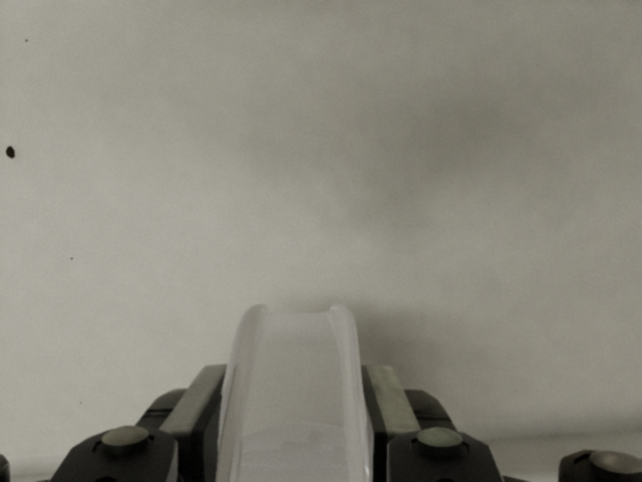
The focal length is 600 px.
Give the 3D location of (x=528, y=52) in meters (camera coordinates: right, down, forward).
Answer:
(0.070, -0.064, 0.203)

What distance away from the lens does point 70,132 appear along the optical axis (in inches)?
8.11

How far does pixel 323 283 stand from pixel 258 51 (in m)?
0.084

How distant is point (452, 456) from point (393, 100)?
0.155 meters

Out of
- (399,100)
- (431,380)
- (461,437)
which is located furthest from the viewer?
(431,380)

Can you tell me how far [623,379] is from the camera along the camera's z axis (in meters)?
0.227

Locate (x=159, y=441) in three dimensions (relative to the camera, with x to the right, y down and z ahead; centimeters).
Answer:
(-1.9, 2.4, 7.1)

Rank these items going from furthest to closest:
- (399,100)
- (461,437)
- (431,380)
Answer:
1. (431,380)
2. (399,100)
3. (461,437)

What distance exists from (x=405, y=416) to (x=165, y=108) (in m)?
0.153

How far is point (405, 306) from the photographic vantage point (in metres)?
0.220

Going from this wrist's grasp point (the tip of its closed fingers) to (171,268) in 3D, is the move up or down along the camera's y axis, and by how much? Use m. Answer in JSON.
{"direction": "up", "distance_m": 0.024}

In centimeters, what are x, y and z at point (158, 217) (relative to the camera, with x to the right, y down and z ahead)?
(-5.8, -0.8, 21.2)

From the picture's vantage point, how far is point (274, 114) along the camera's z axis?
8.10 inches

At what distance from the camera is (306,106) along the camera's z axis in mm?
205

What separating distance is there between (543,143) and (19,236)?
189 millimetres

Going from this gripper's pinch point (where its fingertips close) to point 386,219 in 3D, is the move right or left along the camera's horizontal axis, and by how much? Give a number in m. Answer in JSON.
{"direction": "right", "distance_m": 0.028}

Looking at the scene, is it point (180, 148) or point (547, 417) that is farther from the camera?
point (547, 417)

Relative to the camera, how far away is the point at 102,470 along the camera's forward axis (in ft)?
0.210

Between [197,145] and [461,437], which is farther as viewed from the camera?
[197,145]

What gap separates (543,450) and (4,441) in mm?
204

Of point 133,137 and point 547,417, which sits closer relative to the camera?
point 133,137

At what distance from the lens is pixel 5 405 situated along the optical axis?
226mm

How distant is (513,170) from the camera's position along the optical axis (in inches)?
8.29

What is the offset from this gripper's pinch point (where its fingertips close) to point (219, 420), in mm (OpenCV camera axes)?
(-11, -8, -27)

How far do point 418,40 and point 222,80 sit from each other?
6.8 centimetres

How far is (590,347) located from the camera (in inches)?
8.85

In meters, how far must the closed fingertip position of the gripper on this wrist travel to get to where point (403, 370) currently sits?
0.116
